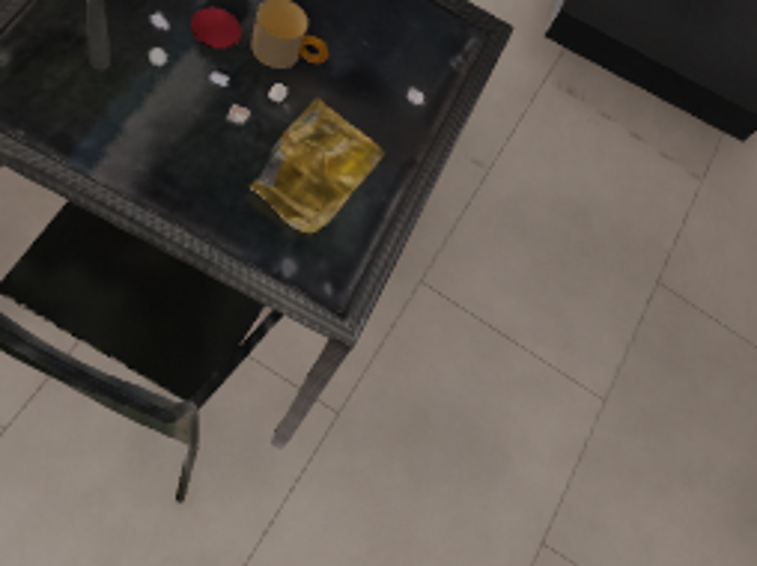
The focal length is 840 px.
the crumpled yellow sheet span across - 15 cm
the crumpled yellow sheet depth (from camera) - 149 cm
